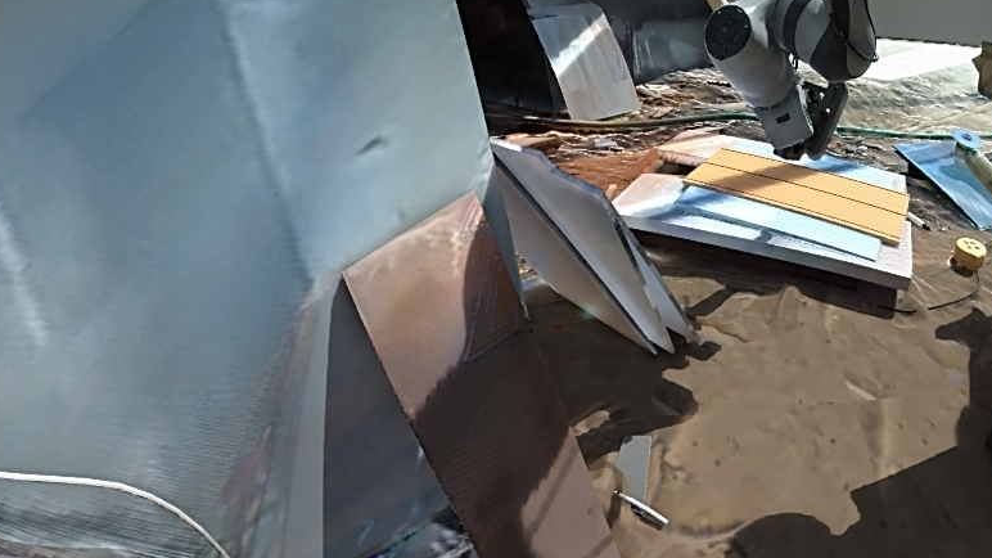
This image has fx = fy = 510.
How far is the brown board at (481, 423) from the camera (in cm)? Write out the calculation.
Physical span ≈ 12.7 cm
Edge pixels: (422, 449), (557, 390)
Span in the image = √((557 - 422)² + (449 - 390)²) = 147 px
Distance from the camera = focal length × physical span / span in the image = 510 × 12.7 / 147 = 44.1 cm
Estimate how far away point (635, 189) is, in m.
1.013
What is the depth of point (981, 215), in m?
0.694
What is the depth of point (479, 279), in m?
0.429
